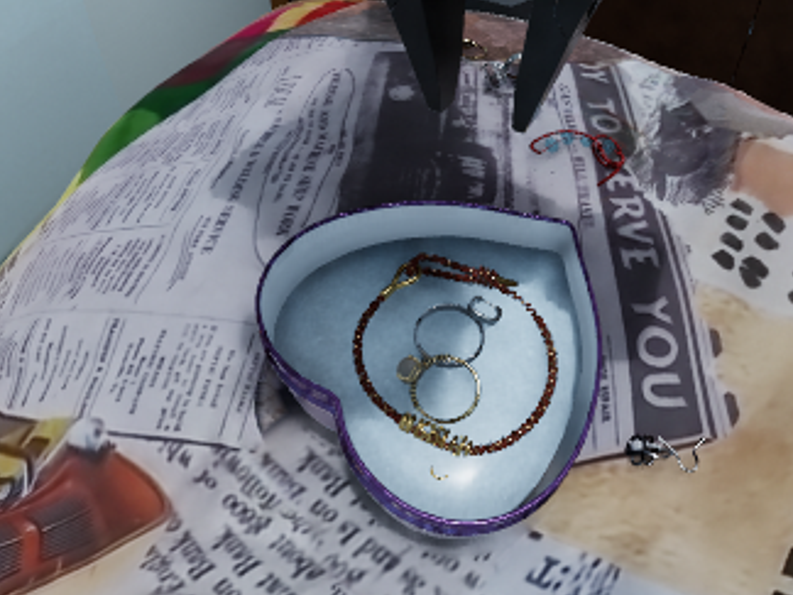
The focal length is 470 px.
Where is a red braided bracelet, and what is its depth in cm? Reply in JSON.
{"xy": [434, 439], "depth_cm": 12.4}
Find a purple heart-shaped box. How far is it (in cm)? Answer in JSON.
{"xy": [395, 224], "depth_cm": 16.1}
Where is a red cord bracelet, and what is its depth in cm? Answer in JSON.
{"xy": [566, 138], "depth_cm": 20.5}
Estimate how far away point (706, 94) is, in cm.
21.4
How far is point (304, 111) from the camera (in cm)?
23.2
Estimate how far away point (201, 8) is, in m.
1.140
